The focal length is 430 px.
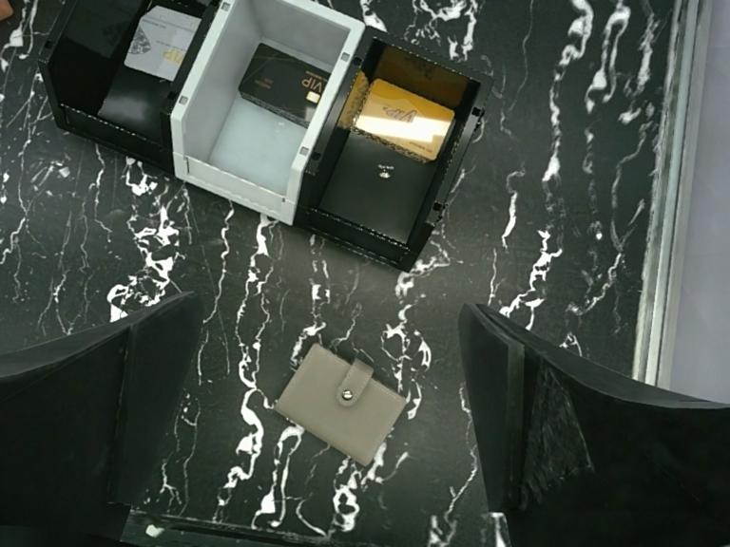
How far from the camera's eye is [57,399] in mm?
84

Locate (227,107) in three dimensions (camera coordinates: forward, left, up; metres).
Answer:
(0.433, 0.138, 0.167)

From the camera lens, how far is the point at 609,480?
74mm

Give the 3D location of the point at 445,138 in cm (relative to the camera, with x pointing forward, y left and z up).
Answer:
(44.5, -8.3, 14.0)

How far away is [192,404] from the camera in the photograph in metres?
0.43

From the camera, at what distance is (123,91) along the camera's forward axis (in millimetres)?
439

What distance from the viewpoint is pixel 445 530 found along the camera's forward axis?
42.7 centimetres

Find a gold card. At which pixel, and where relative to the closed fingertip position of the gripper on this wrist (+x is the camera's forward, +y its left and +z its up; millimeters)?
[425, 122], offset (282, -69, 156)

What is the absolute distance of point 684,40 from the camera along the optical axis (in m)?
0.47

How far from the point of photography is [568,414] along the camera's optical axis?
87mm

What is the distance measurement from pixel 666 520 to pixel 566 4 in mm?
540

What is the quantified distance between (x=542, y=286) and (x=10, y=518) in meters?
0.44

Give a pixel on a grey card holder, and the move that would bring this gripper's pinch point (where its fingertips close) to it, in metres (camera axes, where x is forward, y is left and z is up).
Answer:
[326, 377], offset (0.264, 0.027, -0.093)

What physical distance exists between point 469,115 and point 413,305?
0.611 ft

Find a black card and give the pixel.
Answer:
(264,82)

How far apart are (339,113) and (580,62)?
0.919 ft

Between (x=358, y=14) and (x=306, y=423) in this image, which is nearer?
(x=306, y=423)

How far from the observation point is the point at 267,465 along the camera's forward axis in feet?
1.40

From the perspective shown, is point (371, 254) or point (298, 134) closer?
point (371, 254)

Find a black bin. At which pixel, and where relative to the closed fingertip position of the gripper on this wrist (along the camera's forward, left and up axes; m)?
[82,34], offset (0.237, 0.242, 0.218)
